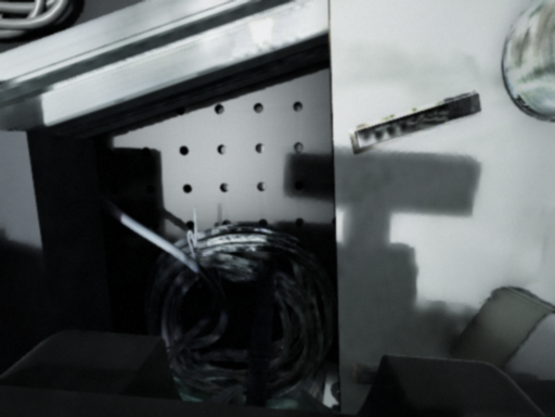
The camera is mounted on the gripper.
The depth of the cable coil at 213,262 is 16.9 centimeters.
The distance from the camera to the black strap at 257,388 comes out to 16.1 centimeters.
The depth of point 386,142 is 12.2 centimeters.
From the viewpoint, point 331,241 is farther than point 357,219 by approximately 5.4 centimeters.
